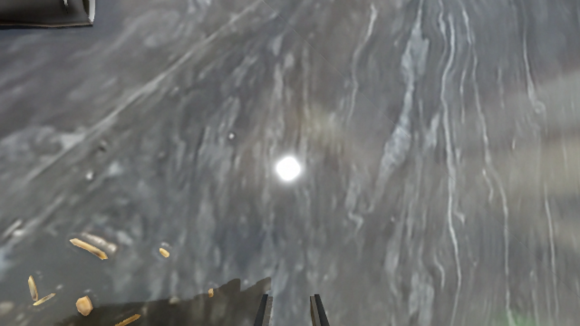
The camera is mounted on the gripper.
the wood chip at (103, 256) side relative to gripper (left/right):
left
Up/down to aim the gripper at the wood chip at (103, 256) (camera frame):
up
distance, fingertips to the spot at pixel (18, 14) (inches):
13.8
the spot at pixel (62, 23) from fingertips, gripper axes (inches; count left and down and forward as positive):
+9.1, -9.7, +1.1
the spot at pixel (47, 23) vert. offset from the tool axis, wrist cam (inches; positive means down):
-9.6
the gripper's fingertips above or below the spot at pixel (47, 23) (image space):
below
